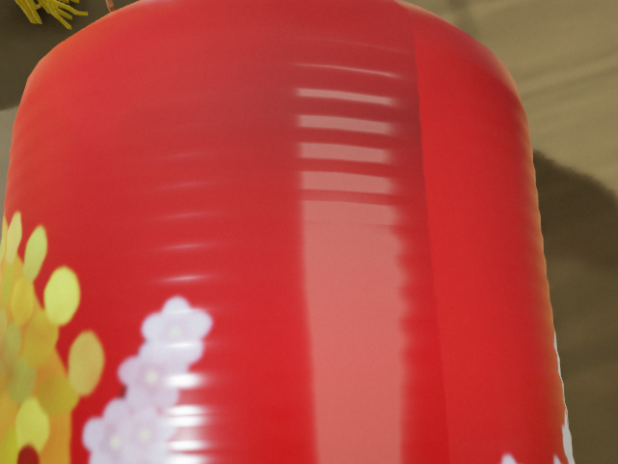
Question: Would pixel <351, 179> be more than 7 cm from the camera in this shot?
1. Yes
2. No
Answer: 1. Yes

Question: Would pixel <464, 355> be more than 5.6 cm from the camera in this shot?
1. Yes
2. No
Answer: 1. Yes

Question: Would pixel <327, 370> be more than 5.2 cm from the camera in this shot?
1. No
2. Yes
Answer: 2. Yes

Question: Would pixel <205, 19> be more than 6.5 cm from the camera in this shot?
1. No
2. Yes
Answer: 2. Yes

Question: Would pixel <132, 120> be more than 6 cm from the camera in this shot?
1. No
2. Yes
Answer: 2. Yes

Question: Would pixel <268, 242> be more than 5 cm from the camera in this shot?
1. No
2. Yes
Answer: 2. Yes

